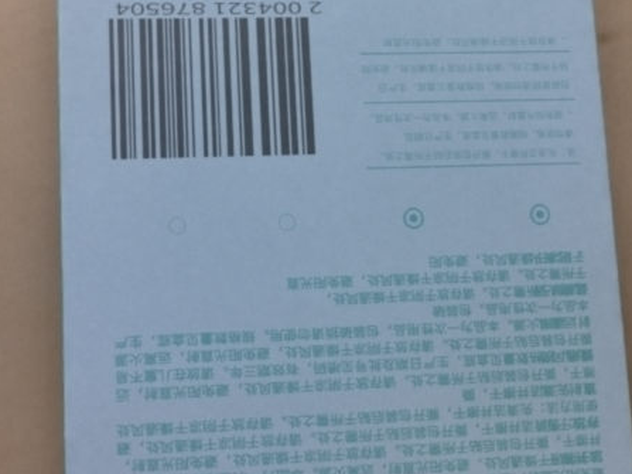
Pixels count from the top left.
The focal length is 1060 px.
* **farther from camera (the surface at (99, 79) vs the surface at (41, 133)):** surface at (41, 133)
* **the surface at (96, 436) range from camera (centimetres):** 12.5
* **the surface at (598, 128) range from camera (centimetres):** 13.8
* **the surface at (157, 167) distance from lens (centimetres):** 13.0
